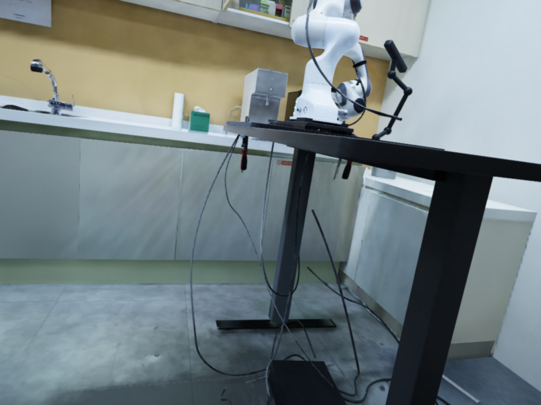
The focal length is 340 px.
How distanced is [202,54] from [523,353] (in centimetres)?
234.6

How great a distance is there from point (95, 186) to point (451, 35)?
2147 millimetres

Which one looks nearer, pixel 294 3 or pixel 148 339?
pixel 148 339

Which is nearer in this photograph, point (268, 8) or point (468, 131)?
point (468, 131)

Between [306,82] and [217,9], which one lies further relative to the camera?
[217,9]

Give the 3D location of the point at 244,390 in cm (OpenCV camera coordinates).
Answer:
(-9.3, 67.0, 122.0)

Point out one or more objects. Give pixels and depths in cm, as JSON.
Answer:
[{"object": "chrome faucet", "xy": [37, 63], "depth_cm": 166.3}, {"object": "green tissue box", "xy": [199, 124], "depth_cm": 216.3}, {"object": "white paper roll", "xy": [179, 102], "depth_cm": 215.6}, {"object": "cabinet door", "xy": [114, 213], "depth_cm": 170.5}]

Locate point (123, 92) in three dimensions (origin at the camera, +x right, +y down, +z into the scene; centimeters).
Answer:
(-91.1, -68.6, 212.3)

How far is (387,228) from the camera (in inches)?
70.47

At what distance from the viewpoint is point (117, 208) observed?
170.3 cm

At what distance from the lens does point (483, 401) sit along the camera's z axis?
132.9cm

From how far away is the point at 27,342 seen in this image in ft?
4.306

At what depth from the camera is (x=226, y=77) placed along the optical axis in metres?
2.272

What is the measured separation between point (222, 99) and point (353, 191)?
105.9 cm

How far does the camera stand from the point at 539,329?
145.4 cm

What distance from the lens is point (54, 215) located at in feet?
5.357

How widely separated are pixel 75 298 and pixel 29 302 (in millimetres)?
185

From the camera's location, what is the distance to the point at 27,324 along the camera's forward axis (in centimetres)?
141.7
